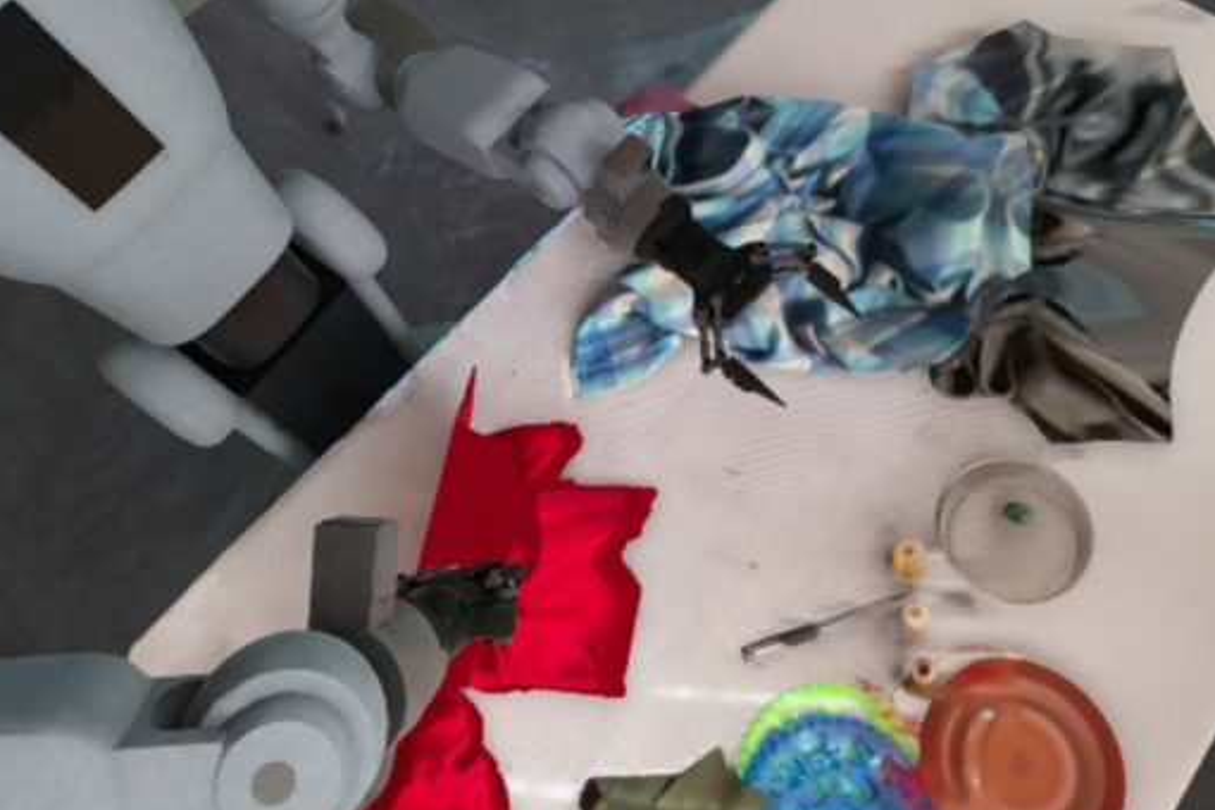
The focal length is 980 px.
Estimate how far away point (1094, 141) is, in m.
0.964
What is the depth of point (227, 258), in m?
0.856
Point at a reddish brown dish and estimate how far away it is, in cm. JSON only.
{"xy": [1016, 806], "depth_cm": 72.1}
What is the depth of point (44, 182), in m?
0.690
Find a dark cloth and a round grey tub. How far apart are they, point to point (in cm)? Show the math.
Dark cloth: pixel (1094, 353), depth ≈ 86.3 cm
Round grey tub: pixel (1030, 577), depth ≈ 81.0 cm
Gap in the image plane ≈ 19.6 cm
Depth gap = 86.3 - 81.0 = 5.3 cm
Total distance = sqrt(gap in the image plane^2 + depth gap^2) = sqrt(19.6^2 + 5.3^2) = 20.3 cm
